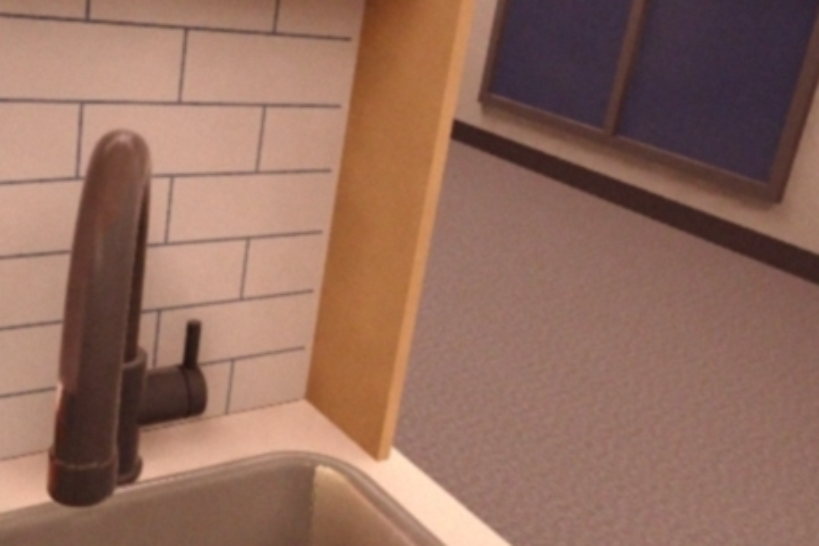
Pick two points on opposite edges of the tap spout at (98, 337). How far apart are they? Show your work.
Real size ≈ 13.8 cm
Opposite edges: (82, 506), (120, 129)
Size in pixels = sqrt((120 - 82)^2 + (506 - 129)^2) = 379 px
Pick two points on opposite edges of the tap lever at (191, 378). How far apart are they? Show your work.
Real size ≈ 5.0 cm
Opposite edges: (187, 322), (195, 417)
Size in pixels = sqrt((195 - 187)^2 + (417 - 322)^2) = 95 px
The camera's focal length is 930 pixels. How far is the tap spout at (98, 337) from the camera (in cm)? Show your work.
Depth = focal length * real size / size in pixels = 930 * 13.8 / 379 = 33.9 cm
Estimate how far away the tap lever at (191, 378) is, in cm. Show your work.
Depth = focal length * real size / size in pixels = 930 * 5.0 / 95 = 48.9 cm
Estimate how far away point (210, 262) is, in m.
0.506
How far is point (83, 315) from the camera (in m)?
0.317
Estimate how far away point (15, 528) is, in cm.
42.1
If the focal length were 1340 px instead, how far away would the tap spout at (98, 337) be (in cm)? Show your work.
Depth = focal length * real size / size in pixels = 1340 * 13.8 / 379 = 48.8 cm
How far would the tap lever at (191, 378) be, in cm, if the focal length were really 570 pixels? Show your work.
Depth = focal length * real size / size in pixels = 570 * 5.0 / 95 = 30.0 cm
